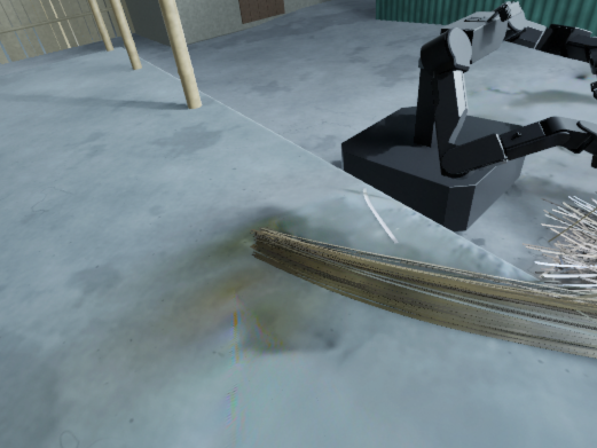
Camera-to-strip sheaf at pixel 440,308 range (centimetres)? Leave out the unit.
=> 78.7
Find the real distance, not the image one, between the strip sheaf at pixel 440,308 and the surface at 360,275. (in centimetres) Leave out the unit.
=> 17.4
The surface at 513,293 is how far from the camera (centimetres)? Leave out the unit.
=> 74.6
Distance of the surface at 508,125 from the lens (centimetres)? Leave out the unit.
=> 166.2
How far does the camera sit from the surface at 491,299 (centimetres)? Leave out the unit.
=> 75.0
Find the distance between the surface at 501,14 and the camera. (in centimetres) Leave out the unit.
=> 118.5
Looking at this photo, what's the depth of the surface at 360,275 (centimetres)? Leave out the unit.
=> 85.7
